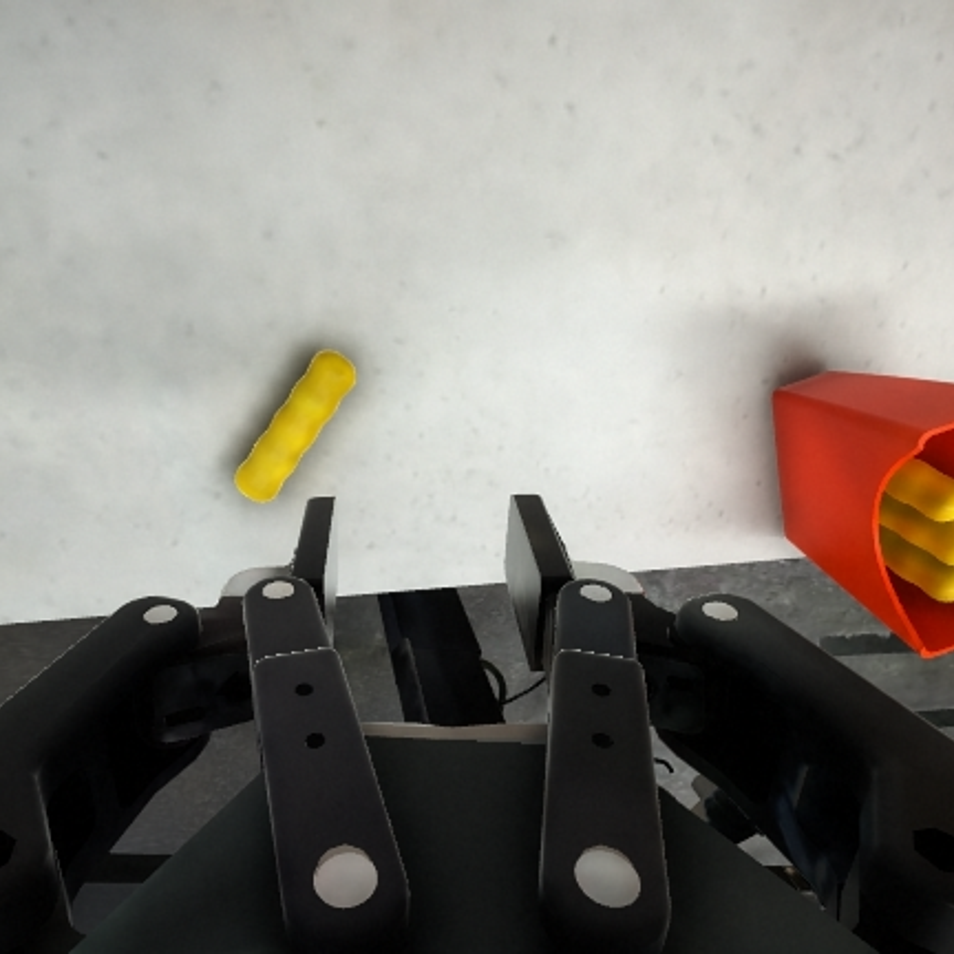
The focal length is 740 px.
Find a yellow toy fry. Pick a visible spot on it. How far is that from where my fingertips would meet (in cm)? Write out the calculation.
Where the fingertips would meet: pixel (423, 533), depth ~ 17.0 cm
Yellow toy fry: pixel (255, 473), depth ~ 23.0 cm
Forward = object depth - fingertip depth = 23.0 - 17.0 = 6.0 cm
Right of the fingertips ~ -4.9 cm
Down from the fingertips ~ -1.4 cm
Total distance = sqrt(forward**2 + right**2 + down**2) = sqrt(6.0**2 + (-4.9)**2 + (-1.4)**2) = 7.9 cm
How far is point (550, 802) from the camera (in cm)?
7.9
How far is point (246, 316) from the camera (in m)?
0.223
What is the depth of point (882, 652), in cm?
147.9
